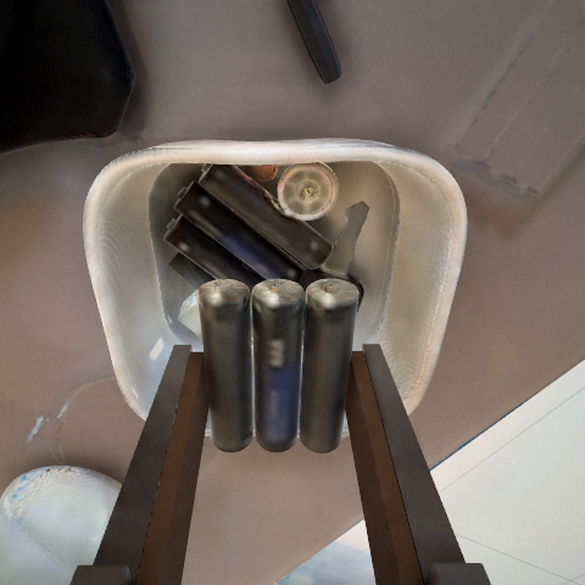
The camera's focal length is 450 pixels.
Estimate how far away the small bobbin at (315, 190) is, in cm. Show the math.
Real size ≈ 1.7 cm
Endpoints: (277, 193), (338, 189)
Size in pixels = √((338 - 277)² + (193 - 189)²) = 61 px
Depth = focal length · real size / size in pixels = 450 · 1.7 / 61 = 12.5 cm
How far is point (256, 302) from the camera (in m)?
0.085
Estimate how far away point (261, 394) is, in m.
0.097
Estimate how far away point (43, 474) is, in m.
0.198
